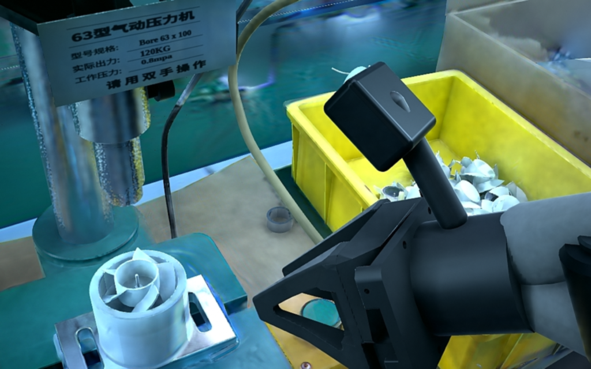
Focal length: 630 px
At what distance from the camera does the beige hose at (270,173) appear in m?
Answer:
The beige hose at (270,173) sits about 0.468 metres away.
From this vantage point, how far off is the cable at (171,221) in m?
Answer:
Around 0.551 metres.
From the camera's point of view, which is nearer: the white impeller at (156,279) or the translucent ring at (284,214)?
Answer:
Going with the white impeller.
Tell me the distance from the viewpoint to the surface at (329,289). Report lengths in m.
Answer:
0.302 metres.
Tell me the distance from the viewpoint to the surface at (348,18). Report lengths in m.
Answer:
Roughly 1.005 metres.
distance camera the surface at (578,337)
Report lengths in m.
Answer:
Maybe 0.263 metres.
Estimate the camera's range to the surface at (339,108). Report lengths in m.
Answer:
Looks like 0.283 metres.
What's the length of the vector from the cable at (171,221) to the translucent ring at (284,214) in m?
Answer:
It's about 0.102 metres.
